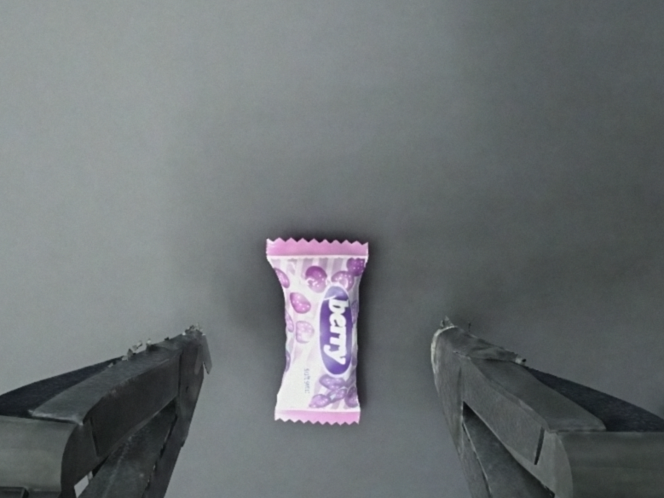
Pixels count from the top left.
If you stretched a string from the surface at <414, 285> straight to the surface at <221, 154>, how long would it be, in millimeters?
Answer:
65 mm.
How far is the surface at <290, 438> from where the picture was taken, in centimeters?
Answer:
20.0 cm.
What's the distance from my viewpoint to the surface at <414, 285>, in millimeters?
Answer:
176 mm.
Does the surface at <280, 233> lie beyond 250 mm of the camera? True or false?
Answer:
False.
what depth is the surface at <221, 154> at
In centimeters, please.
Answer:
16.1 cm.
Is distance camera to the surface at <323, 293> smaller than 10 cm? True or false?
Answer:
False.
